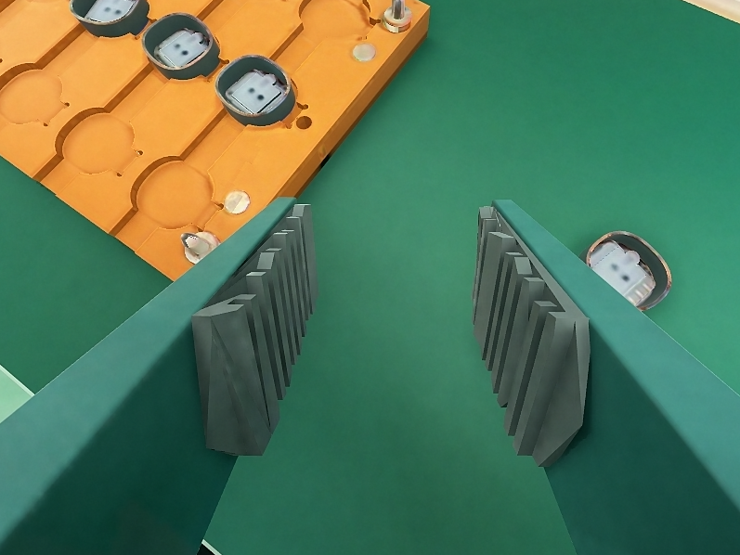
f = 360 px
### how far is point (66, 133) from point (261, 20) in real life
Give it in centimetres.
around 9 centimeters

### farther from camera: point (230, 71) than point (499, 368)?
yep

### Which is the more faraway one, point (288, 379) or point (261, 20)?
point (261, 20)

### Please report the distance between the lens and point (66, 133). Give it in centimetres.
around 14 centimeters

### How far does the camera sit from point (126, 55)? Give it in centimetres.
around 15 centimeters

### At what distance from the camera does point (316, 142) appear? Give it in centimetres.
around 13 centimeters

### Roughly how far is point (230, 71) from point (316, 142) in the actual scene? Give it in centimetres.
around 5 centimeters

